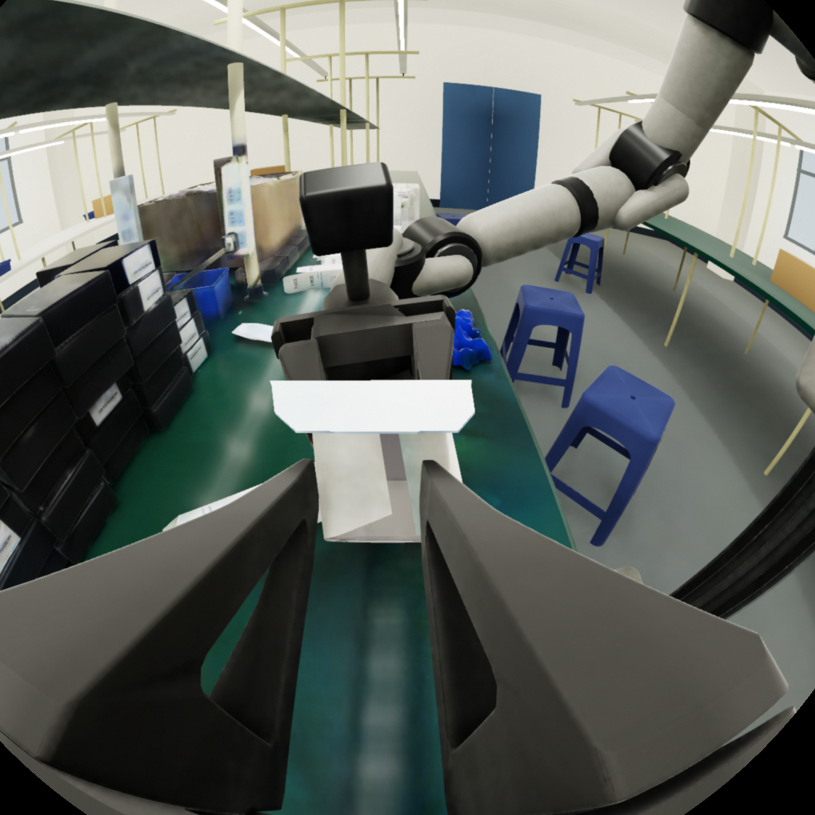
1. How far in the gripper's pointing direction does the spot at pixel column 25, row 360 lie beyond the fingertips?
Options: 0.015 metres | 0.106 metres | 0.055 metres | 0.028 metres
0.106 metres
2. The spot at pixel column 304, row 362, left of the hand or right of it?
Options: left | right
left
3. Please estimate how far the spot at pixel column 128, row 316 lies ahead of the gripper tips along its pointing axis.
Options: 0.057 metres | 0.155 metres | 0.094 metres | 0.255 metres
0.255 metres
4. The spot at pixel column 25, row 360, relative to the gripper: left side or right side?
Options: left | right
left
